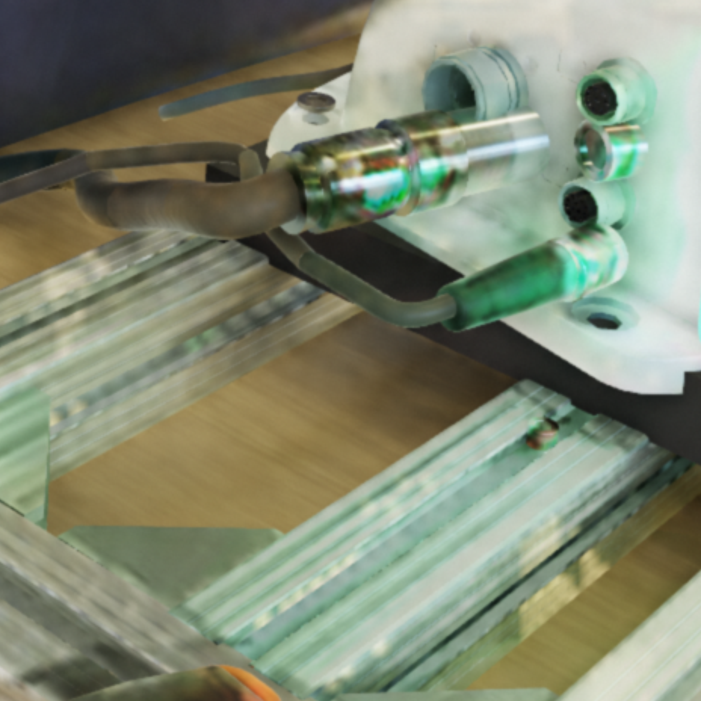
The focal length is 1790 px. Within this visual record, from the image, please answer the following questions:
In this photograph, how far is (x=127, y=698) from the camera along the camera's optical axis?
0.318m

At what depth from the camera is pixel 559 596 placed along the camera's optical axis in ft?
1.467

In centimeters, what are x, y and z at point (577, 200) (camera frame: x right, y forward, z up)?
(5.7, 45.1, 3.8)

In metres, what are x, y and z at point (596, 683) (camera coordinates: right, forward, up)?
(0.050, 0.372, -0.067)

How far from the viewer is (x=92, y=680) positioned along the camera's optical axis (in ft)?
1.172

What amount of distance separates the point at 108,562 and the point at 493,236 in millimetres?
150

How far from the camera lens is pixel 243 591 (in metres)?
0.385

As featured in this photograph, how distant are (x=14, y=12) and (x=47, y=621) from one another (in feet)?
0.947

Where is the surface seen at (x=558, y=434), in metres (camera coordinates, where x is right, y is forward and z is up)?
(0.054, 0.470, -0.022)

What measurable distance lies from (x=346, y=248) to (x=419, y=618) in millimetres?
139

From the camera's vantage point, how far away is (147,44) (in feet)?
2.220

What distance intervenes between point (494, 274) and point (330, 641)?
10.0 centimetres

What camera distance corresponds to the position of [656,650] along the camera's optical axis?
38.3 cm

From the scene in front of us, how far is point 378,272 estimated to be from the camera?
491mm

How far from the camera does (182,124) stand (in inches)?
26.81

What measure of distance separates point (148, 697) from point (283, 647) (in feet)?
0.181

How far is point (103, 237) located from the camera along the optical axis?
596 mm
